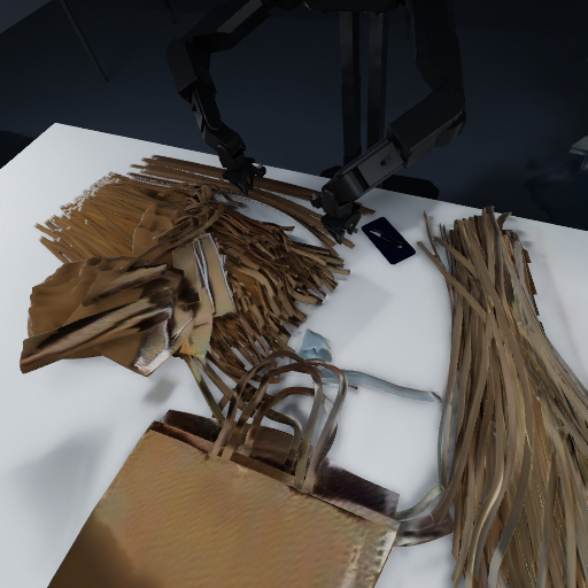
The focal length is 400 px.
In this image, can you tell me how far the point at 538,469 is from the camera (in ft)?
2.48

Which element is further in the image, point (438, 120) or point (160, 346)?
point (160, 346)

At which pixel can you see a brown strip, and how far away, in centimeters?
(509,466), 76.8 centimeters

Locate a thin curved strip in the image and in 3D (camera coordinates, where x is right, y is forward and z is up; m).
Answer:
[439,453], at (0.302, 0.832, -0.330)

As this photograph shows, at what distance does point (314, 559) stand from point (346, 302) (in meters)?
0.58

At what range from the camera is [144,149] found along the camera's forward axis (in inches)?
62.47

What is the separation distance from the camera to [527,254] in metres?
1.07

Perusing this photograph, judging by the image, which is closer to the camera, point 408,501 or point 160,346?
point 408,501

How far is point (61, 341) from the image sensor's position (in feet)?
3.09

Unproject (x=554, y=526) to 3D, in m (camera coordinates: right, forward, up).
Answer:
(0.464, 0.714, -0.415)

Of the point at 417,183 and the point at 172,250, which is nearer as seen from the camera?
the point at 172,250

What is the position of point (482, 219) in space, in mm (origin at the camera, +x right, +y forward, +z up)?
(502, 1064, 197)

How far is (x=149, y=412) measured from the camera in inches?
38.30

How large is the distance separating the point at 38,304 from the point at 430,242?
1.08 metres

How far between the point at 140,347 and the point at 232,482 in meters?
0.40

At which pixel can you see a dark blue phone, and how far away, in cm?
(383, 225), 118.5 cm

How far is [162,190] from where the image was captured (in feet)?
4.43

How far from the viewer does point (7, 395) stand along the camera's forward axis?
105.5 centimetres

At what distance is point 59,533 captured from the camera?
851 millimetres

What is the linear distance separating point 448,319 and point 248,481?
60.3 centimetres
